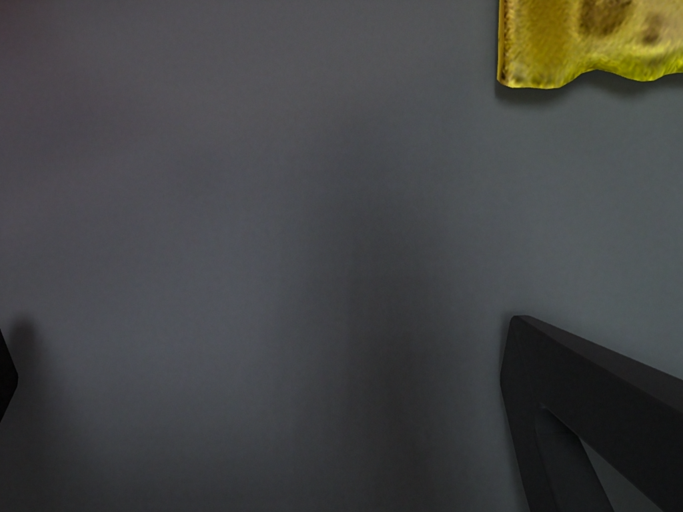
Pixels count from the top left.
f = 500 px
Would the spot at pixel (665, 476) be more than 7 cm from the camera in this shot? (yes/no)
=> No.
the depth at the spot at pixel (514, 442)?
=> Approx. 7.8 cm.
From the spot at pixel (659, 57), how far is the spot at pixel (586, 44)?
=> Approx. 1.3 cm.
How much distance separates the camera from the spot at pixel (529, 478)?
=> Approx. 7.2 cm.
I need to know if the spot at pixel (586, 44) is closer than 7 cm to the camera. (yes/no)
=> No.
How far would I have to move to get from the spot at pixel (514, 442) to the spot at pixel (665, 476) in a straight line?
=> Approx. 3.6 cm.
From this vantage point, how far off is the spot at pixel (659, 57)?
=> Approx. 8.6 cm.
